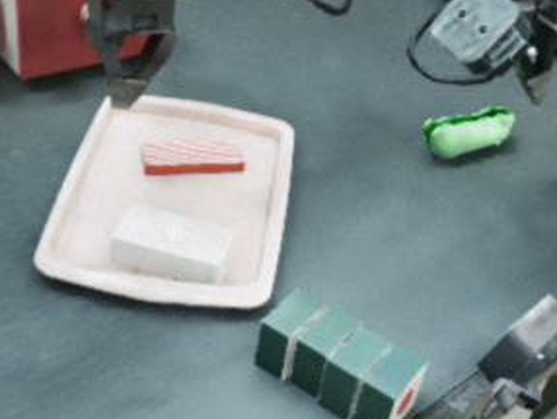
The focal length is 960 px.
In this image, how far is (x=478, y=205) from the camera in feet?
2.375

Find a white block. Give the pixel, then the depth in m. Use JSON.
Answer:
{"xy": [148, 244], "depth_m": 0.600}

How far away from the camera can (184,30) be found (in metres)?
0.876

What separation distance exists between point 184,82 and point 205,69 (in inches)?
1.23

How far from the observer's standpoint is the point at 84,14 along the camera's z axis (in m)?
0.747

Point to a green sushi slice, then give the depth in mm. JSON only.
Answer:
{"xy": [312, 351], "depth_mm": 531}

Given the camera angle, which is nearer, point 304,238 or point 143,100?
point 304,238

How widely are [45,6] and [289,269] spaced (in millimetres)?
275

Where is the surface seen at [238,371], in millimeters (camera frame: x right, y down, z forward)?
(-23, 94, 559)

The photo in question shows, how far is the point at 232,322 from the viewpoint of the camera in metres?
0.590

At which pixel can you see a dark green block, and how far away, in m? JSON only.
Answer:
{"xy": [372, 406], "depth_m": 0.519}

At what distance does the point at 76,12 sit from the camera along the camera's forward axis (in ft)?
2.452

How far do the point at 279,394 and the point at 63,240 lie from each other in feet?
0.593

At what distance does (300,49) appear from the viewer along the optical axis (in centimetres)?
87.9

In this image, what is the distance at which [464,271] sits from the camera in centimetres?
65.9

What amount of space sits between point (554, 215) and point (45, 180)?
0.377 metres

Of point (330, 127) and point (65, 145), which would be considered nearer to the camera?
point (65, 145)

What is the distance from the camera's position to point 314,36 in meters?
0.904

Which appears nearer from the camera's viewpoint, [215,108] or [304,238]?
[304,238]

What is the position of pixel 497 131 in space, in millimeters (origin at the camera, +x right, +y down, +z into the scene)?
(178, -64, 776)
